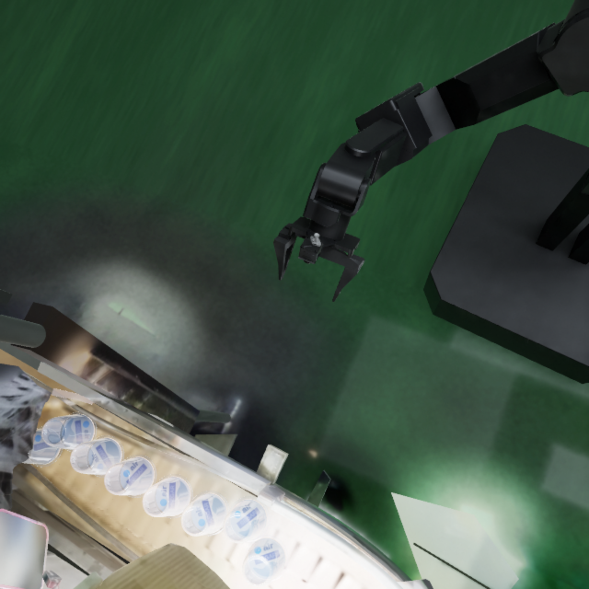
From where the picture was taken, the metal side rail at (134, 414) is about 101 centimeters away.
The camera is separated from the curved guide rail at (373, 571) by 86 centimeters.
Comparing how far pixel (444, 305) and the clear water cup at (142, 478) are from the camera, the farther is pixel (444, 305).
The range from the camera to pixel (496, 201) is 162 centimeters.
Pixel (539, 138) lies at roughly 165 centimeters from the camera.
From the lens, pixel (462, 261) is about 159 centimeters away.
